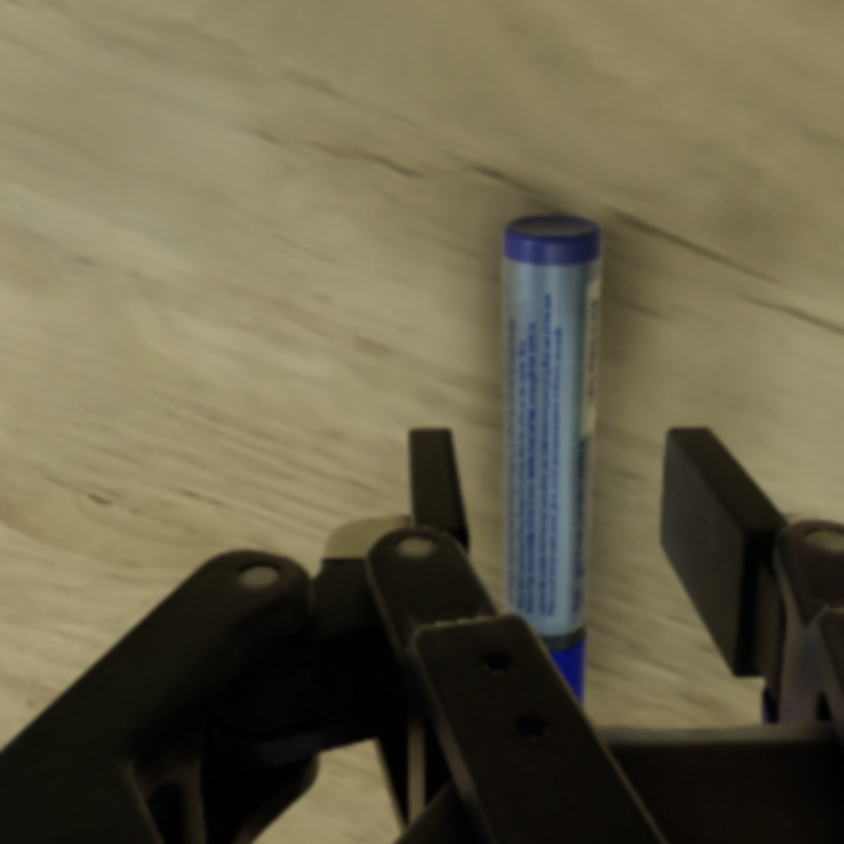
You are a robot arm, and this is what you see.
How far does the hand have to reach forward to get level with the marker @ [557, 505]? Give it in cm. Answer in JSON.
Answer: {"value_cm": 3.0}
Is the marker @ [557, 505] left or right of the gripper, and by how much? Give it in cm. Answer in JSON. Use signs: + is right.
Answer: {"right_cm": 0.6}
